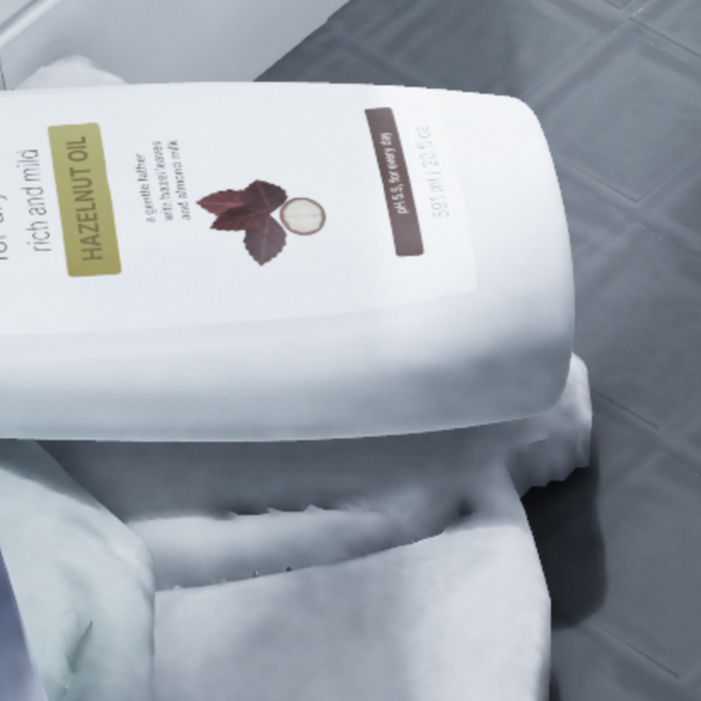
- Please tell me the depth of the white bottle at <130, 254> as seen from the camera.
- 105.8 centimeters
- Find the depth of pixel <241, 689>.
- 104.4 centimeters
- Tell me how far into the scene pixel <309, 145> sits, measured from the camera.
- 108.9 centimeters
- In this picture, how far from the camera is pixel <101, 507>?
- 107.0 centimeters
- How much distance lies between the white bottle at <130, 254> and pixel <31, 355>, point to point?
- 3.5 centimeters
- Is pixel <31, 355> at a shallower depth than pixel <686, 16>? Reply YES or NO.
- YES
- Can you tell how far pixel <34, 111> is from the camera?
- 109.8 centimeters
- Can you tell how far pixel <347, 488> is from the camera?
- 108.0 centimeters
